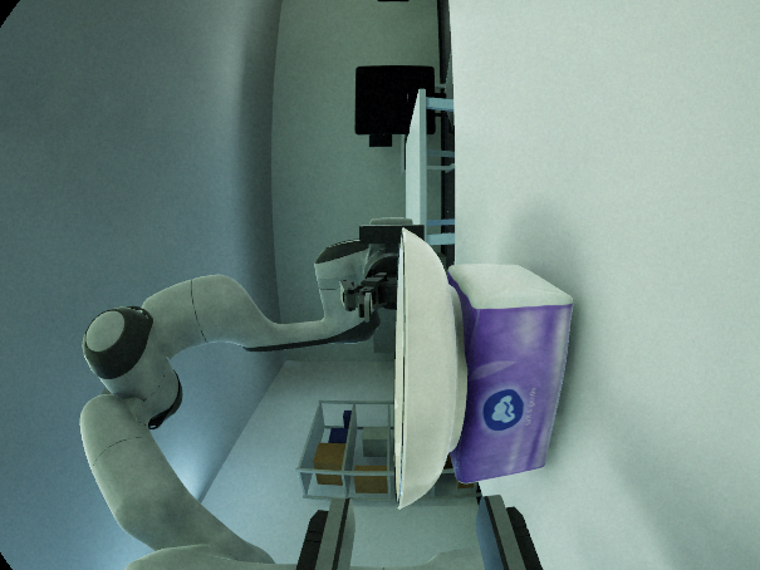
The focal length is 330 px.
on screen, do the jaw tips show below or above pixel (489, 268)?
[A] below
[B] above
A
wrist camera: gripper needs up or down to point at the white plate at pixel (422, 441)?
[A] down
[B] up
B
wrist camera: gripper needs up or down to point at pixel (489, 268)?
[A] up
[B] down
A
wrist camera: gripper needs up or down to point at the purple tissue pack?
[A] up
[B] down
A
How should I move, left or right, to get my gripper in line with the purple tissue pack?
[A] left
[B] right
B
